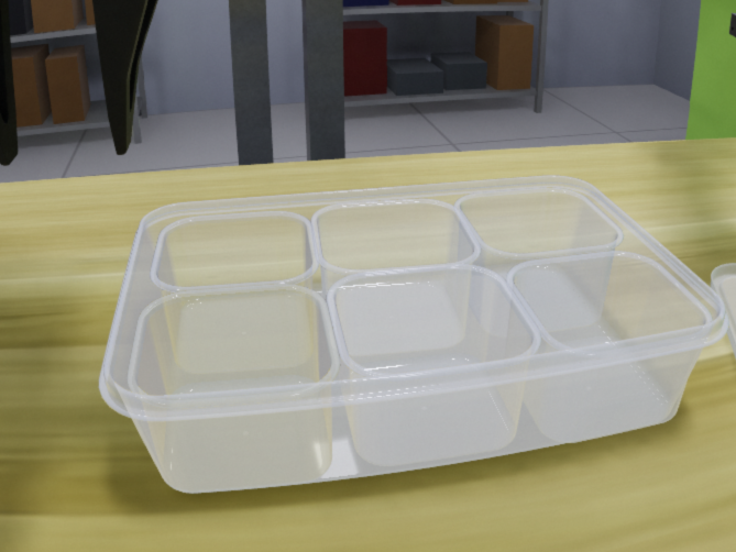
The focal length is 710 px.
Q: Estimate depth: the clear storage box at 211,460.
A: 285 millimetres from the camera.
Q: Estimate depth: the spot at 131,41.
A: 211 millimetres from the camera.
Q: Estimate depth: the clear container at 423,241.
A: 444 millimetres from the camera.
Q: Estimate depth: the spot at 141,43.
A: 245 millimetres from the camera.
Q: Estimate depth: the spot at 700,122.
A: 849 millimetres from the camera.
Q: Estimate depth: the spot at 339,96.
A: 878 millimetres from the camera.
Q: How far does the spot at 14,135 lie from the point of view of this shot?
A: Approximately 248 millimetres.
